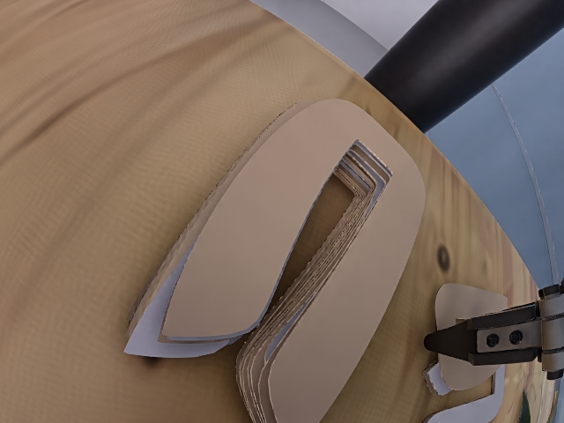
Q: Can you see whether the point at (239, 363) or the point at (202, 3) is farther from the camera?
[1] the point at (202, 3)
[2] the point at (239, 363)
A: [1]
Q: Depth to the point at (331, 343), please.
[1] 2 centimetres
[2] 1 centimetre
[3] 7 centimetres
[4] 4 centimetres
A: [3]
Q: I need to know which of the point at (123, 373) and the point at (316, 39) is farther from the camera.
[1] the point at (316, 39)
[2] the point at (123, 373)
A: [1]
